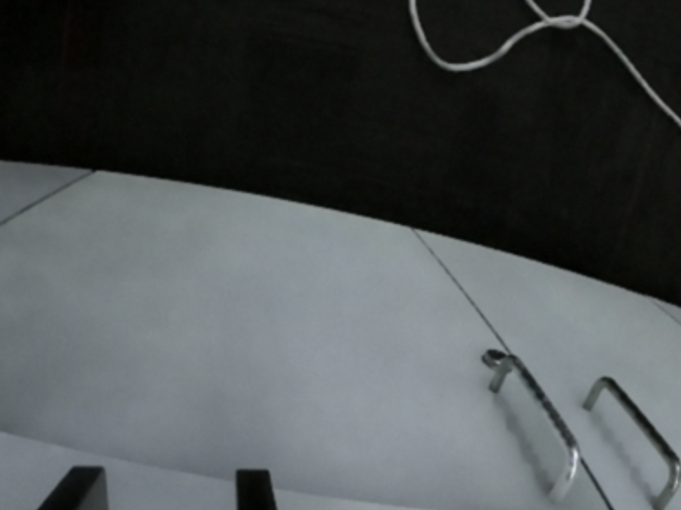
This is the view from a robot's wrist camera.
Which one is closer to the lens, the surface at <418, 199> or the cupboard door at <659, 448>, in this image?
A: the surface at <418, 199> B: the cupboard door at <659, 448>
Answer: B
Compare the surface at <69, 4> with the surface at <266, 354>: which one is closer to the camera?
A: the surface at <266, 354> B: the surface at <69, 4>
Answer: A
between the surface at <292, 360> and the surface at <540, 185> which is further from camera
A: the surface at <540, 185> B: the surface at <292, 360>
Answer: A
